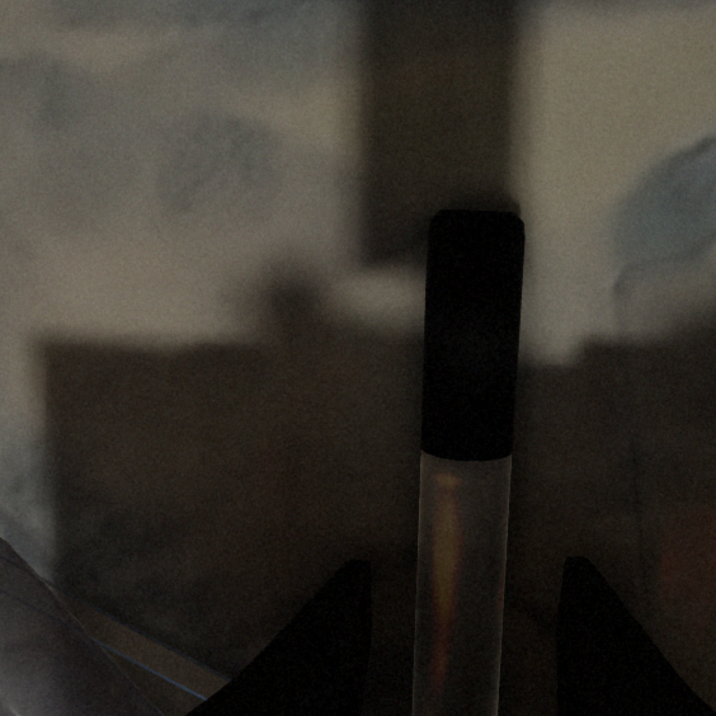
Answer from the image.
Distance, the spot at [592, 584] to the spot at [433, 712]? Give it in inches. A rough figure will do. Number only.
1
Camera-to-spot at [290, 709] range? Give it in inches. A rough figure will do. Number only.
3
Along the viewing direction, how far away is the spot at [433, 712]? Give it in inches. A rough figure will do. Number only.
4
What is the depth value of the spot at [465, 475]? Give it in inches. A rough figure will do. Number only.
4
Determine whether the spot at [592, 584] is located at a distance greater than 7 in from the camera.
No.
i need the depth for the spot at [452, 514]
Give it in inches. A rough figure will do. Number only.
4
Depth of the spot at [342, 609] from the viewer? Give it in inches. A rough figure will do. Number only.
4
